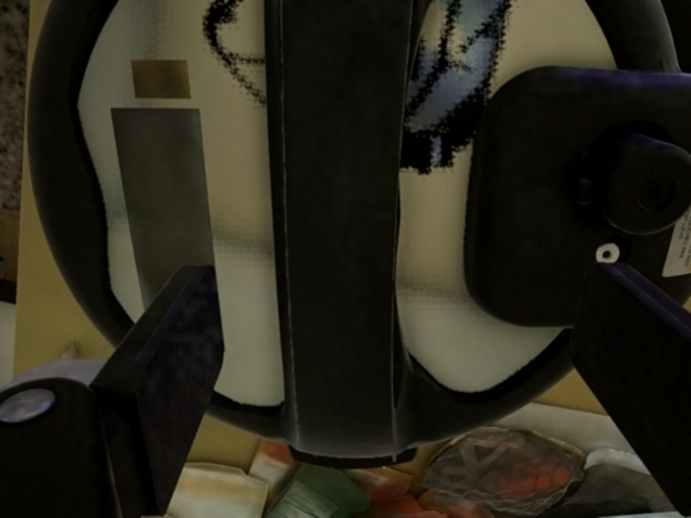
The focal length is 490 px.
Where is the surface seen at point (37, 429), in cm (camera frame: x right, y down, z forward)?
(-2.8, 1.6, 4.5)

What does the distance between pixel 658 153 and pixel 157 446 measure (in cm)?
15.0

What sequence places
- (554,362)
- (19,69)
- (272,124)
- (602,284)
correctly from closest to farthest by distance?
1. (602,284)
2. (272,124)
3. (554,362)
4. (19,69)

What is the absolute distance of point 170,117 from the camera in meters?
0.174

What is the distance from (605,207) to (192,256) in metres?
0.147

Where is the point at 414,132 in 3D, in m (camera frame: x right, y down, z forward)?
(0.024, -0.044, 0.174)

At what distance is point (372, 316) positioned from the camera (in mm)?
140

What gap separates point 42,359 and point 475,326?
0.500 meters

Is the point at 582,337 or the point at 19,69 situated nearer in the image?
the point at 582,337

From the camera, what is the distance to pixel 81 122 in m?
0.178

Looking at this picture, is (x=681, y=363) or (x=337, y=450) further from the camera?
(x=337, y=450)

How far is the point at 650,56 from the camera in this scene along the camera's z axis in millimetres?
168

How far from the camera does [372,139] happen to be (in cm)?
12.4

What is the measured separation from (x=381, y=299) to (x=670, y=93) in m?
0.117

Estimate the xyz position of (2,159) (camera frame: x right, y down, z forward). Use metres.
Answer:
(-0.478, -0.138, 0.689)

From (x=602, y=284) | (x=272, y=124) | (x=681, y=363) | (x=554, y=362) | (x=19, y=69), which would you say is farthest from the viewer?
(x=19, y=69)

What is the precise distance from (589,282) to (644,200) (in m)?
0.078

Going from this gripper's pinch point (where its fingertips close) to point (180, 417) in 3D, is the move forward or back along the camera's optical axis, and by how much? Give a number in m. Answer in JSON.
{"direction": "back", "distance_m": 0.029}

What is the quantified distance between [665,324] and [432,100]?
0.396 feet

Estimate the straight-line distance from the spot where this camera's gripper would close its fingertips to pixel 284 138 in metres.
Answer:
0.052

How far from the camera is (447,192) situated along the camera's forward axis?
7.14 inches

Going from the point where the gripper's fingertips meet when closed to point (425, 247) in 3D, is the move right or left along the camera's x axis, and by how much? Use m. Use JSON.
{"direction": "right", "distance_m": 0.021}

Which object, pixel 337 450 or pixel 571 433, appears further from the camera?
pixel 571 433

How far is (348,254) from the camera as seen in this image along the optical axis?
132 millimetres

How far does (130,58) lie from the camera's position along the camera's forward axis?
0.556ft

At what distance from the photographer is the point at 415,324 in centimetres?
20.3

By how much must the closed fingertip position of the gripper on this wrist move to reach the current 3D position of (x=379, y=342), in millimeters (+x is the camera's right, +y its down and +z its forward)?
(0, 17, 43)
